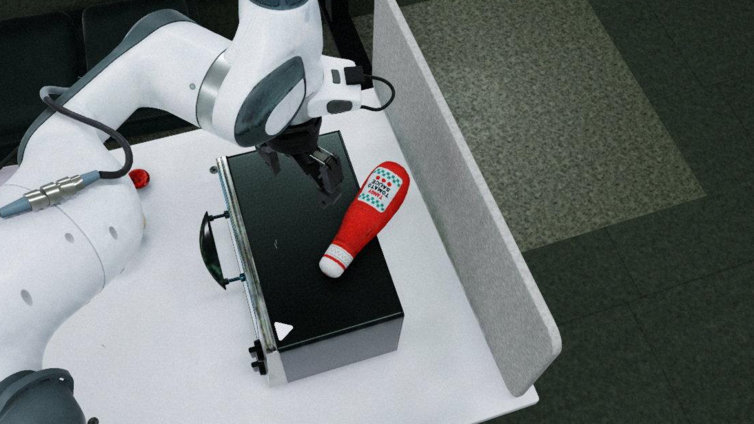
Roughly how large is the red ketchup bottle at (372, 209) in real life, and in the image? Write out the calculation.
Real span: about 21.8 cm
Edges: (328, 275), (401, 166)
Span in the image = sqrt((401 - 328)^2 + (275 - 166)^2) = 131 px
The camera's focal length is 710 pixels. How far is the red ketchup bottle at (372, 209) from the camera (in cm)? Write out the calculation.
Depth = focal length * real span / span in the image = 710 * 21.8 / 131 = 118.2 cm
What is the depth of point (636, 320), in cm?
200.3
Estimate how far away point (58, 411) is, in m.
0.506
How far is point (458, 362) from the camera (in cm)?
132.4
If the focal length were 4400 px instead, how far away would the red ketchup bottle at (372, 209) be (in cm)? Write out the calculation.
Depth = focal length * real span / span in the image = 4400 * 21.8 / 131 = 732.2 cm
